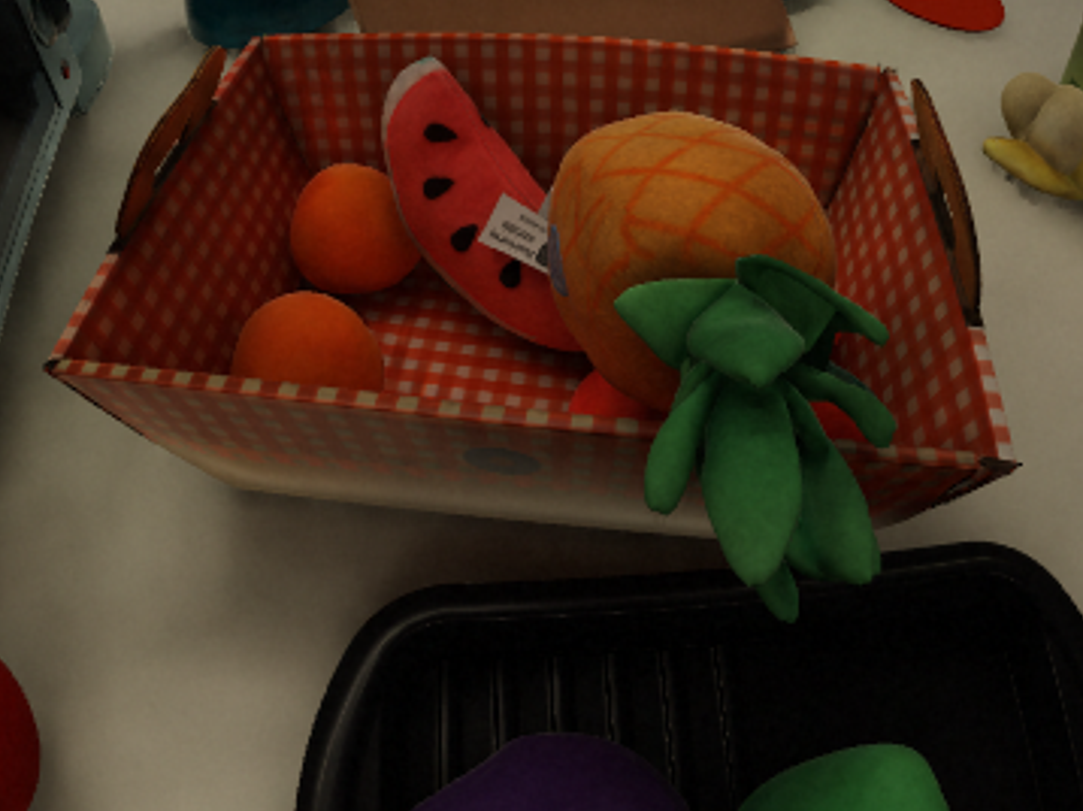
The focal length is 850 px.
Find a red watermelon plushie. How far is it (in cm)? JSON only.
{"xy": [470, 174], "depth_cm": 30.0}
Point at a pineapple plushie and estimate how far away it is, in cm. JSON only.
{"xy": [679, 313], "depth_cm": 18.3}
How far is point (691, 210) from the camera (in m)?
0.193
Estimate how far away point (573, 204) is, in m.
0.225
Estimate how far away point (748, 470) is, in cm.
14.6
